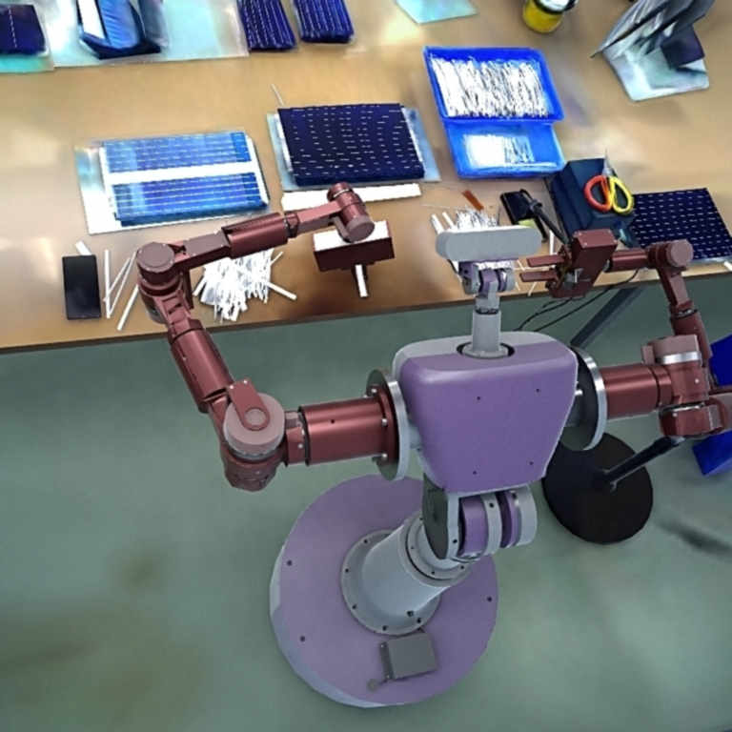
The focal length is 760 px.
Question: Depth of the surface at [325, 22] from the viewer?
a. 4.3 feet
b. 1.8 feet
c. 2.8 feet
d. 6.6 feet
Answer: d.

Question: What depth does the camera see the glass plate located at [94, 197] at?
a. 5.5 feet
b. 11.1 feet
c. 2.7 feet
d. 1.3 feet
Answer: a.

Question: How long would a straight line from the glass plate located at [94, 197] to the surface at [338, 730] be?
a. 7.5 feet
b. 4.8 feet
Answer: b.

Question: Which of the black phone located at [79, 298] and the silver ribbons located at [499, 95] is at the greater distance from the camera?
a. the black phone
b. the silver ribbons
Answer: b.

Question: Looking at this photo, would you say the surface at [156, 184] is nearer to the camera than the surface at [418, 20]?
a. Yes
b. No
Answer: a.

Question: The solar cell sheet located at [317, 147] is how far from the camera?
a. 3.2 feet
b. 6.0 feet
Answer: b.

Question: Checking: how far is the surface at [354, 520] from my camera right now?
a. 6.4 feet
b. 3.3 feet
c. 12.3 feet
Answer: a.

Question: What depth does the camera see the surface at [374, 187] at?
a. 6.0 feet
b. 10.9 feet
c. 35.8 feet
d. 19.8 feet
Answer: a.

